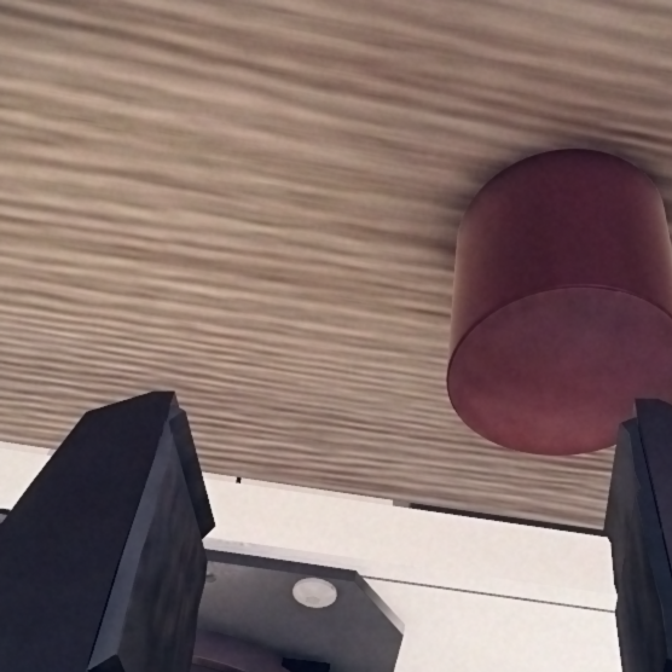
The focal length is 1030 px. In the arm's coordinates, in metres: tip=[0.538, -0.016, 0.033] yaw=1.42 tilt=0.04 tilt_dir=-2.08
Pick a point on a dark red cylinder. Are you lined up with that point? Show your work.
Dark red cylinder: at (548, 249)
Spot straight below the gripper: (442, 144)
Offset right in the image: about 0.019 m
Offset up in the image: about -0.001 m
Image right, in the arm's axes = (cos(yaw), sin(yaw)) = (cos(1.42), sin(1.42)) = (0.150, 0.989)
Image up, in the arm's axes = (-sin(yaw), cos(yaw)) = (-0.989, 0.150)
Move = offset right * image right + offset up * image up = 0.019 * (0.150, 0.989) + (-0.001) * (-0.989, 0.150) = (0.004, 0.019) m
Target = tip + move = (0.538, -0.016) + (0.004, 0.019) = (0.542, 0.003) m
Distance to move = sqrt(0.004^2 + 0.019^2) = 0.019 m
Lined up (within 0.02 m)? 0.019 < 0.02, so yes
